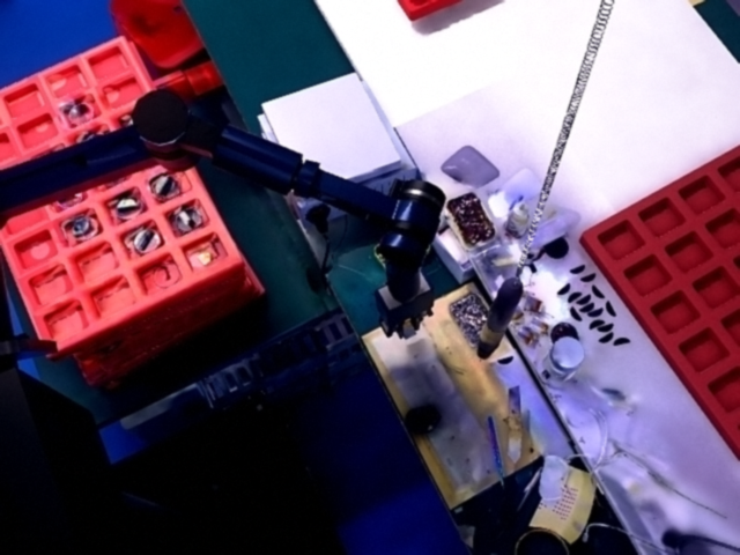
The range from the camera to the yellow dotted sheet at (571, 513) is 1.3 metres.
The range from the camera to the point at (416, 105) is 1.5 metres.
The range from the camera to the red tray at (43, 244) is 1.4 metres.
The range from the camera to the point at (268, 13) is 1.7 metres.
The range from the camera to the point at (343, 280) is 1.5 metres.
The range from the camera to the point at (154, 180) is 1.4 metres.
Between the point at (184, 35) and the point at (613, 220), the lens is nearest to the point at (613, 220).
The direct distance between the red tray at (43, 244) and the yellow dotted sheet at (571, 513) works out to 1.0 metres.
